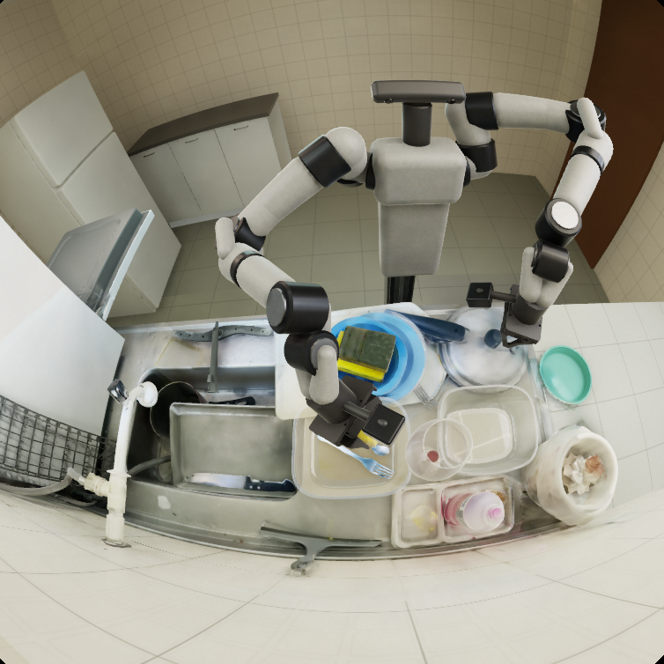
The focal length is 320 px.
Straight-line distance, pixel (428, 300) to the tap at (114, 483): 1844 mm.
In this image, the depth of the green dish at (565, 379) is roughly 651 mm.
Of the tap at (114, 483) and the white waste bin at (540, 468), the camera is farther from the white waste bin.
The z-distance from the camera to pixel (512, 325) is 466 mm.
